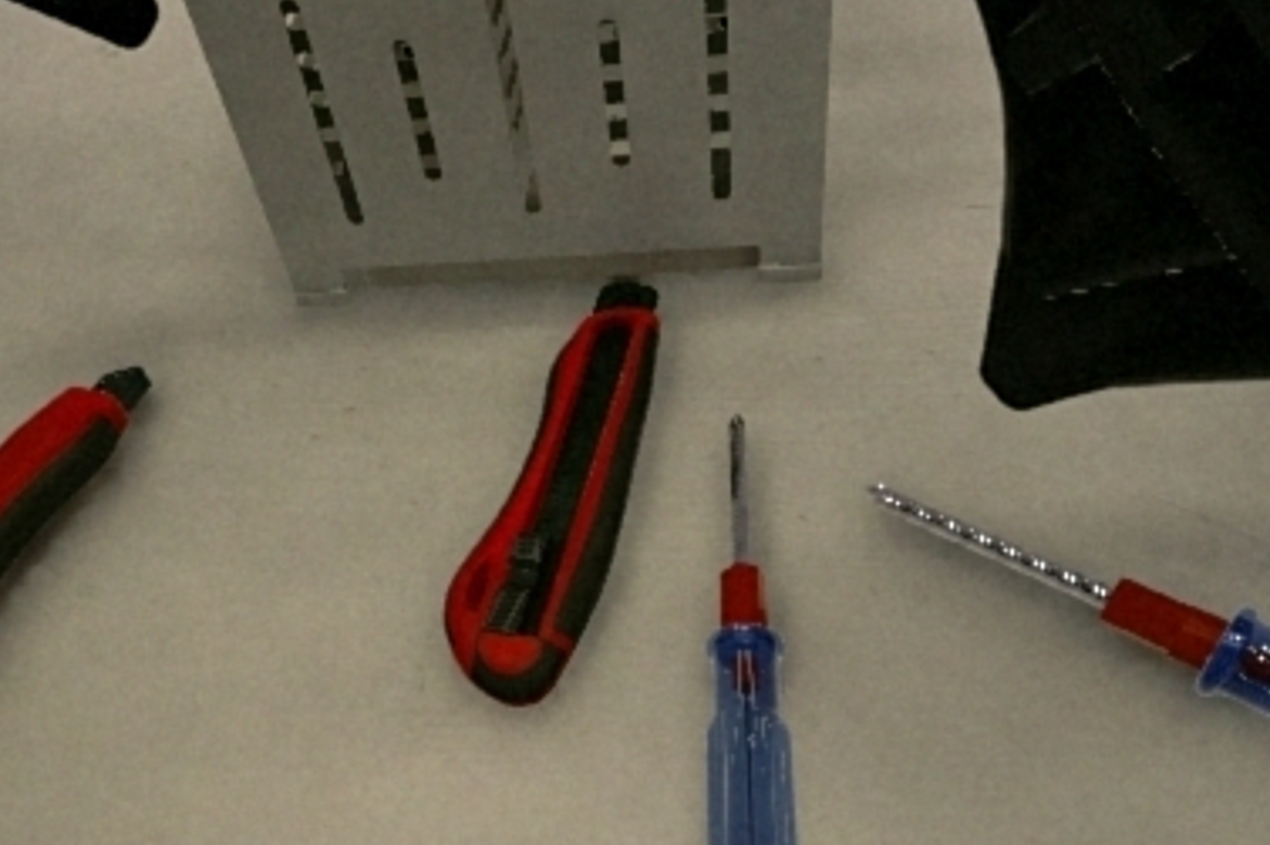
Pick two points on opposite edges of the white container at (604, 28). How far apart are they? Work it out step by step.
Physical size ≈ 18.9 cm
Opposite edges: (202, 48), (831, 16)
Apparent size = √((831 - 202)² + (48 - 16)²) = 630 px
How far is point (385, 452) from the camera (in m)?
0.383
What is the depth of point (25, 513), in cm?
36.7
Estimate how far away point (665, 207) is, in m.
0.384
